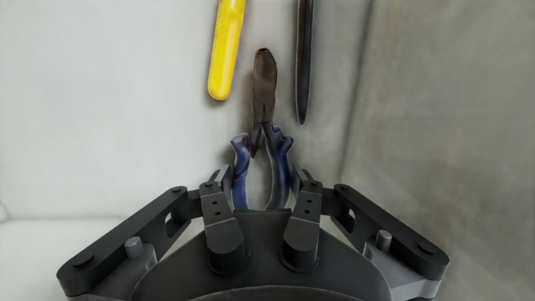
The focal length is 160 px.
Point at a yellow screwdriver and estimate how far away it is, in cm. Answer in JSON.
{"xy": [219, 91], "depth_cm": 13.1}
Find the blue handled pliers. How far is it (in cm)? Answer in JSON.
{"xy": [276, 152], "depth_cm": 13.5}
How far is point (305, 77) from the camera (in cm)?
13.4
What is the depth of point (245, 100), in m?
0.15
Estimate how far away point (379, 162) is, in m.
0.12
